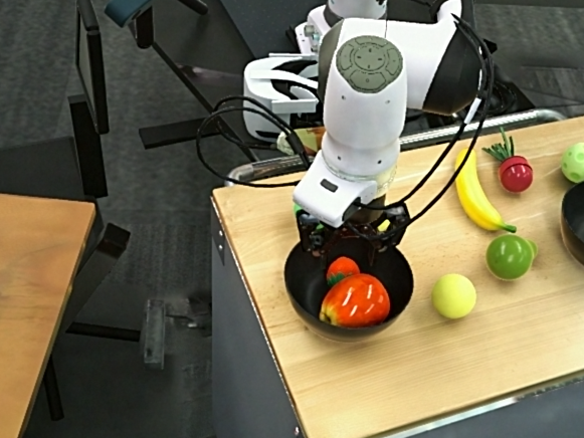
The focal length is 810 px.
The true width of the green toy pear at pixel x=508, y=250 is 0.06 meters.
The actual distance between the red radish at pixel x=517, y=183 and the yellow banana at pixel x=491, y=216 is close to 0.09 meters.
